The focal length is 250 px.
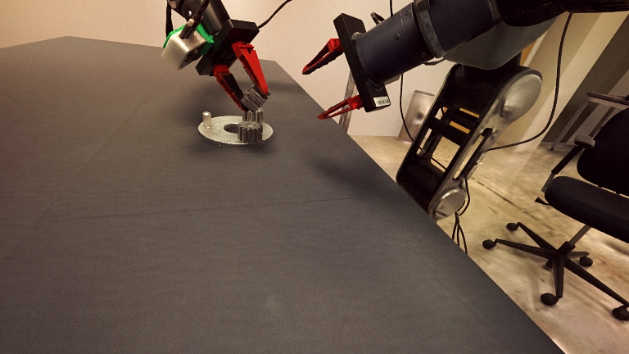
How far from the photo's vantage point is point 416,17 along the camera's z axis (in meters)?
0.226

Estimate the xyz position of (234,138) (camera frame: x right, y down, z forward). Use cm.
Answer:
(-14.2, -6.9, 44.0)

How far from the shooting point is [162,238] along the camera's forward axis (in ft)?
0.798

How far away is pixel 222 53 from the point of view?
1.138 ft

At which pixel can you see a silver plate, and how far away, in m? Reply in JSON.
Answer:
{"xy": [208, 127], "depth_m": 0.460}

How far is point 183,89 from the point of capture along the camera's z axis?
66.1 cm

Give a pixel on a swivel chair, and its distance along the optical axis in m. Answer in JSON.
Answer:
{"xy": [591, 200], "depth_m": 1.222}

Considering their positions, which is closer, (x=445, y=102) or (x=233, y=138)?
(x=233, y=138)

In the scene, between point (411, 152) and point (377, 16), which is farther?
point (411, 152)

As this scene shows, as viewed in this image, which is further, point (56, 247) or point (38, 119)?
point (38, 119)

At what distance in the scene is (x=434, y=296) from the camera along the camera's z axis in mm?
234

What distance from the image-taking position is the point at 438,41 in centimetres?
22.2

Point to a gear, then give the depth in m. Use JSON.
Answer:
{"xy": [245, 131], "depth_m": 0.420}

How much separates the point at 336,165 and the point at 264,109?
0.299m

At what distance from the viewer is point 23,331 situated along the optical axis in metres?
0.163

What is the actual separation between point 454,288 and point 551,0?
0.783 feet

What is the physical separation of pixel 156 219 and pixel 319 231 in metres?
0.176

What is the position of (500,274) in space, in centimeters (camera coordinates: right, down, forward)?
(111.9, 58.5, 148.7)

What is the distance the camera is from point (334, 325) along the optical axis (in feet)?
0.646

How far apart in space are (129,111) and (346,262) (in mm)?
513
